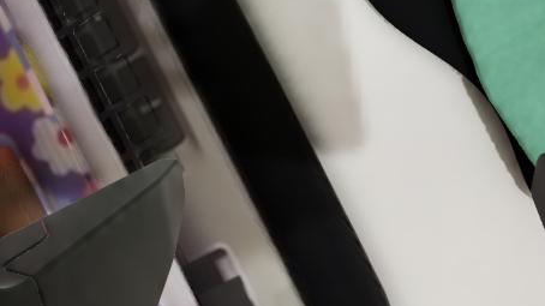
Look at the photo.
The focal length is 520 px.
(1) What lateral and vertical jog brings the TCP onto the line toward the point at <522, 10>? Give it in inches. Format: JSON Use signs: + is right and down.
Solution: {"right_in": 2.6, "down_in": -0.7}
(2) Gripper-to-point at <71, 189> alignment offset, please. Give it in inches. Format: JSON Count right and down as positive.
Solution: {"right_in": -3.8, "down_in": 1.5}
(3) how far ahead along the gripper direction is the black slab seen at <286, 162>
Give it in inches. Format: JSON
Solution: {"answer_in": 3.5}
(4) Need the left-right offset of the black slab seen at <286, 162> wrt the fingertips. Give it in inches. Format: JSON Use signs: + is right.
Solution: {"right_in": -0.8}
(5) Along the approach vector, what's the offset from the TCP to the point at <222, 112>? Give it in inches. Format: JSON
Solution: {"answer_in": 4.0}
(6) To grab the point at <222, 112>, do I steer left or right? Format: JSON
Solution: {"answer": "left"}
